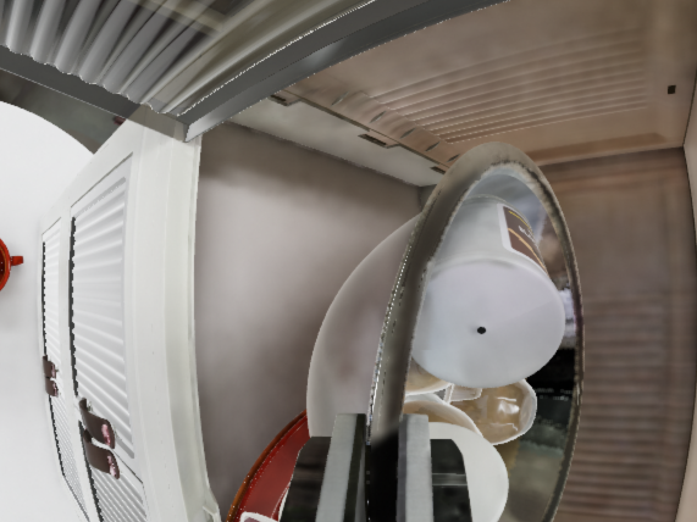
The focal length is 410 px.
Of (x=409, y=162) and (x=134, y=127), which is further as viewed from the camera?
(x=409, y=162)

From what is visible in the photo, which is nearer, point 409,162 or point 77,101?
point 409,162

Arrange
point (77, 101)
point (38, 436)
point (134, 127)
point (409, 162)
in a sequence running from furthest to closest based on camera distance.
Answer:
1. point (77, 101)
2. point (38, 436)
3. point (409, 162)
4. point (134, 127)

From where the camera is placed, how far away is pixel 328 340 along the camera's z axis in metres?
0.126

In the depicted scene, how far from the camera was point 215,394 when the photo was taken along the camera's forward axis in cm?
22.6

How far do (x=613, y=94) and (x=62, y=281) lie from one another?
500 mm

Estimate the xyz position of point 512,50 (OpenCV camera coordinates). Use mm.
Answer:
(77, -102, 167)

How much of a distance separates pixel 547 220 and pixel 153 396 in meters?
0.212

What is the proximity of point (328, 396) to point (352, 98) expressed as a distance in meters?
0.177

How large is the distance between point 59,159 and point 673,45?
2.611 feet

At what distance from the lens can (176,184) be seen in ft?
0.568

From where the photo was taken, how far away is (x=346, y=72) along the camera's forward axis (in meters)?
0.200

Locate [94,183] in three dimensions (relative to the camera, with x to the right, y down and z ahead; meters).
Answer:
(-0.201, -0.058, 0.276)

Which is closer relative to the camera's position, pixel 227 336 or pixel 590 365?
pixel 227 336

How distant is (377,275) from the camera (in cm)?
11.8

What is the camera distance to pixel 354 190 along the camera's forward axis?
13.21 inches

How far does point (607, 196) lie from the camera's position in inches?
11.70

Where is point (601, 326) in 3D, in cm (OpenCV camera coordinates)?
(21.2, 5.7, 29.6)

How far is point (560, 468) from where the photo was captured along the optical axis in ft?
0.615

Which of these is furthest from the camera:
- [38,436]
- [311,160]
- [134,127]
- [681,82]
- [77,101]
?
[77,101]

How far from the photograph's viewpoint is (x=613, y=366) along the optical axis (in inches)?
11.29

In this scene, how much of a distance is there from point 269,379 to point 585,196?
11.61 inches

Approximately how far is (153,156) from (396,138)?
0.168m
